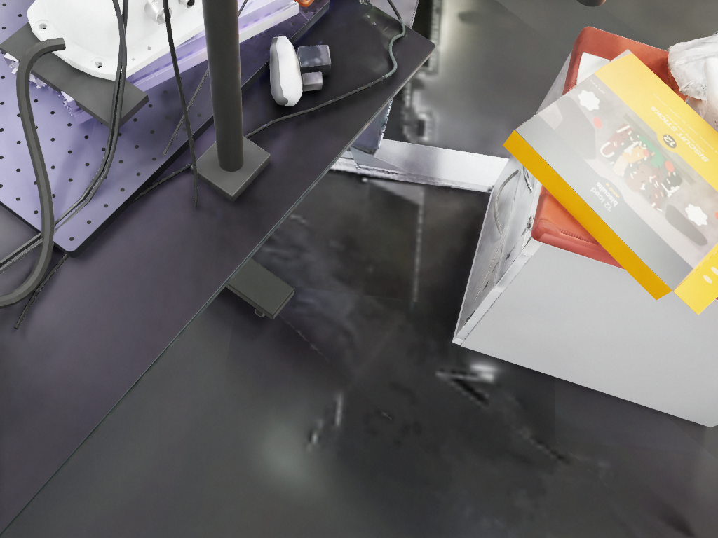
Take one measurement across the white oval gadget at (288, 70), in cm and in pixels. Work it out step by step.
True size: about 3.5 cm
Edge pixels: (270, 72), (300, 70)
Size in the image = sqrt((300 - 270)^2 + (72 - 70)^2) = 30 px
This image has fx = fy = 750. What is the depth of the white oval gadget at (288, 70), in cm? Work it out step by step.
Distance from the camera = focal length * true size / size in the image = 750 * 3.5 / 30 = 87.5 cm
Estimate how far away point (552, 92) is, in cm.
131.3
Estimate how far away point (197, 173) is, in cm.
82.5
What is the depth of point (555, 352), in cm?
142.6
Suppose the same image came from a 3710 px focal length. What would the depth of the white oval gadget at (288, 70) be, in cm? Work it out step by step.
Distance from the camera = focal length * true size / size in the image = 3710 * 3.5 / 30 = 432.8 cm
